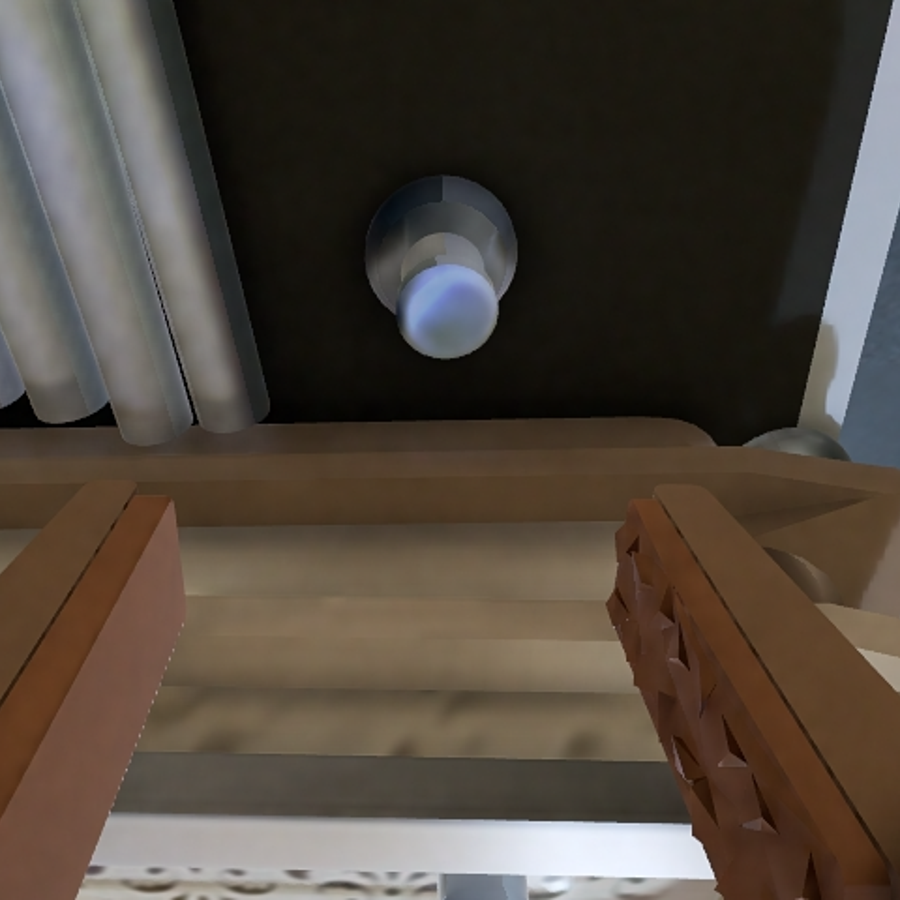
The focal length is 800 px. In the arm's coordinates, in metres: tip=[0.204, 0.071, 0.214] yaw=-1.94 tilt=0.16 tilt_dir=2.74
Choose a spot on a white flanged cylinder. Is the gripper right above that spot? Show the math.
White flanged cylinder: at (430, 280)
Spot straight below the gripper: (398, 168)
Error right in the picture ≈ 0.006 m
Error up in the picture ≈ -0.010 m
Picture right, in the arm's axes = (cos(yaw), sin(yaw)) = (cos(-1.94), sin(-1.94)) = (-0.361, -0.933)
Picture up, in the arm's axes = (-sin(yaw), cos(yaw)) = (0.933, -0.361)
Move = error right * picture right + error up * picture up = 0.006 * (-0.361, -0.933) + (-0.010) * (0.933, -0.361) = (-0.011, -0.002) m
Target = tip + move = (0.204, 0.071) + (-0.011, -0.002) = (0.193, 0.069) m
Distance to move = sqrt((-0.011)^2 + (-0.002)^2) = 0.011 m
Lined up (within 0.02 m)? 0.011 < 0.02, so yes
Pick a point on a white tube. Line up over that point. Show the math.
White tube: at (158, 165)
Spot straight below the gripper: (398, 168)
Error right in the picture ≈ -0.046 m
Error up in the picture ≈ 0.005 m
Picture right, in the arm's axes = (cos(yaw), sin(yaw)) = (cos(-1.94), sin(-1.94)) = (-0.361, -0.933)
Picture up, in the arm's axes = (-sin(yaw), cos(yaw)) = (0.933, -0.361)
Move = error right * picture right + error up * picture up = -0.046 * (-0.361, -0.933) + 0.005 * (0.933, -0.361) = (0.021, 0.041) m
Target = tip + move = (0.204, 0.071) + (0.021, 0.041) = (0.225, 0.112) m
Distance to move = sqrt(0.021^2 + 0.041^2) = 0.046 m
Lined up before the move (within 0.02 m)? 0.046 >= 0.02, so no
